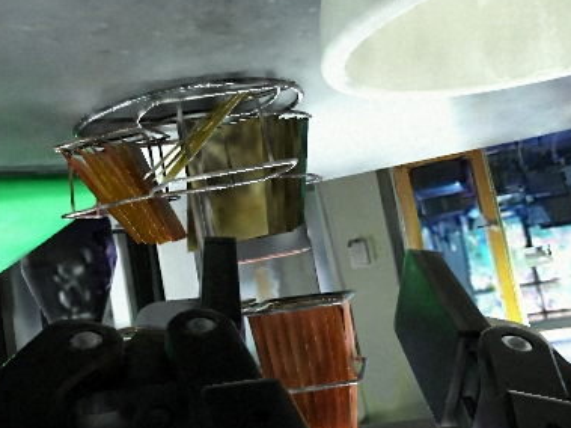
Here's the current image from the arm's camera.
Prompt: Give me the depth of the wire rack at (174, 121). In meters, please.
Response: 0.425

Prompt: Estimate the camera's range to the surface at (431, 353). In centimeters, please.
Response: 15.0

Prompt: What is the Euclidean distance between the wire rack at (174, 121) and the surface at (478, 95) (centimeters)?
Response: 27.6

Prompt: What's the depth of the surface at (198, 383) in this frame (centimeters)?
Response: 10.7

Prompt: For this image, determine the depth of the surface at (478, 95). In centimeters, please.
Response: 59.0

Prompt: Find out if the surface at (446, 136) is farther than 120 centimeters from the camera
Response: no

